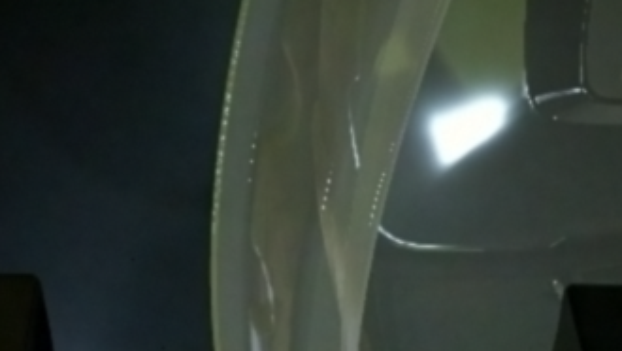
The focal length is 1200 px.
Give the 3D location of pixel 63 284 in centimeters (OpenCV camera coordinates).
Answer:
(-3.7, 1.6, 17.9)

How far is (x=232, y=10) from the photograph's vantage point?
0.513 feet

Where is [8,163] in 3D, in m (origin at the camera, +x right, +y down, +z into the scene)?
(-0.041, -0.002, 0.161)

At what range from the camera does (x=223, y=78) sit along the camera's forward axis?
0.535 ft

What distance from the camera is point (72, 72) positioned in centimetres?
15.5

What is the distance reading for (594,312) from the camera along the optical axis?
0.351 ft

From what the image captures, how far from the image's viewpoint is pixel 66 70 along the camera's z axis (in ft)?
0.507

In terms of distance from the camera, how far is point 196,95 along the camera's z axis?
0.164m

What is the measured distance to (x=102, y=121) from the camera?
162 millimetres

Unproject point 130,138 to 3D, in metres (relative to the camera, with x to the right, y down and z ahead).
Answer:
(-0.025, -0.005, 0.165)

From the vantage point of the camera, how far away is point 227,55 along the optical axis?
0.161 m

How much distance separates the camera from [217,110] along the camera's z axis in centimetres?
16.7
